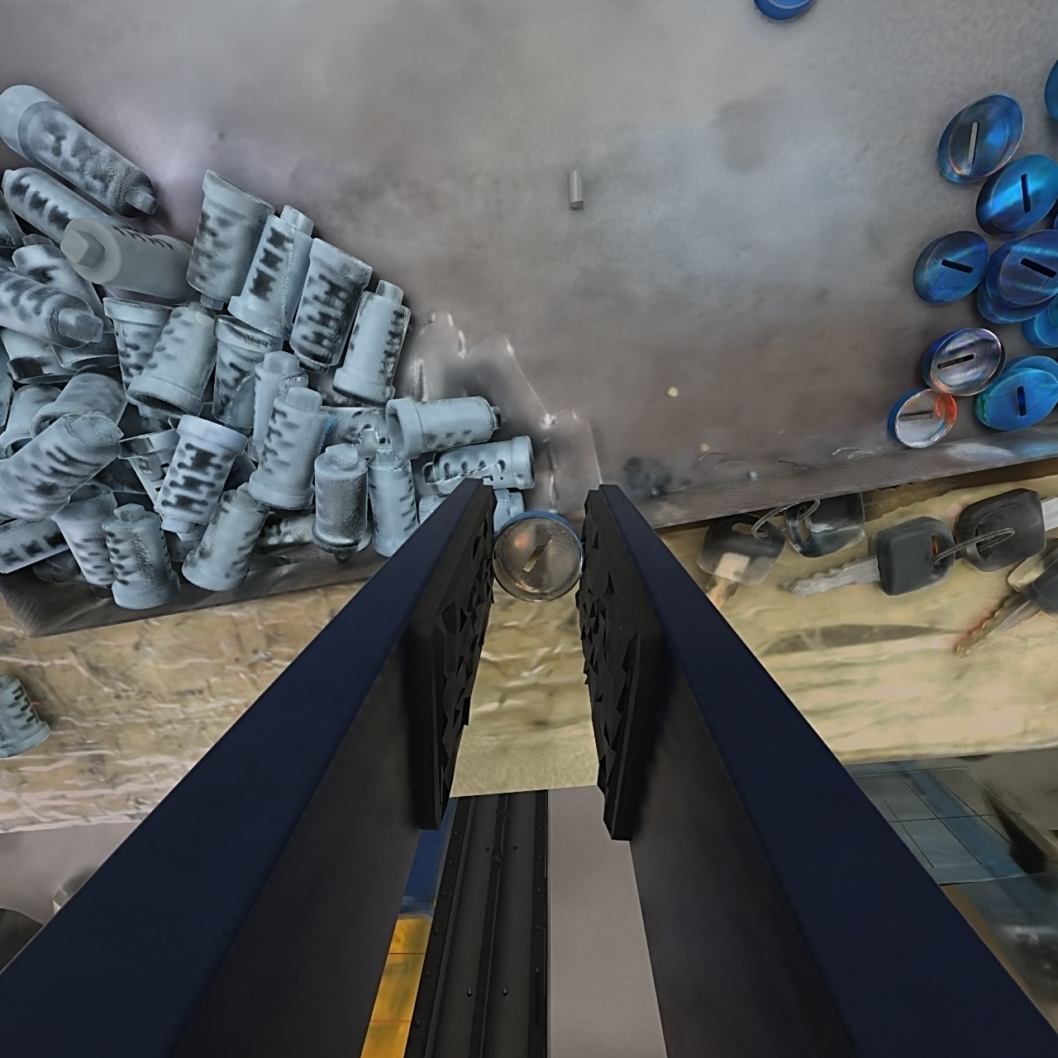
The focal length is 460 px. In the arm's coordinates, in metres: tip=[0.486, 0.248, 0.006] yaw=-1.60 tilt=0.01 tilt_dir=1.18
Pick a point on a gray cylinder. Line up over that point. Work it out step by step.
Gray cylinder: at (113, 254)
Where the gripper would land: (542, 473)
Offset right in the picture ≈ -0.108 m
Offset up in the picture ≈ 0.055 m
Picture right, in the arm's axes = (cos(yaw), sin(yaw)) = (cos(-1.60), sin(-1.60)) = (-0.029, -1.000)
Picture up, in the arm's axes = (-sin(yaw), cos(yaw)) = (1.000, -0.029)
Move = offset right * picture right + offset up * picture up = -0.108 * (-0.029, -1.000) + 0.055 * (1.000, -0.029) = (0.058, 0.106) m
Goal = tip + move = (0.486, 0.248) + (0.058, 0.106) = (0.544, 0.354) m
Length of the move = sqrt(0.058^2 + 0.106^2) = 0.121 m
Lined up already (within 0.02 m)? 0.121 >= 0.02, so no
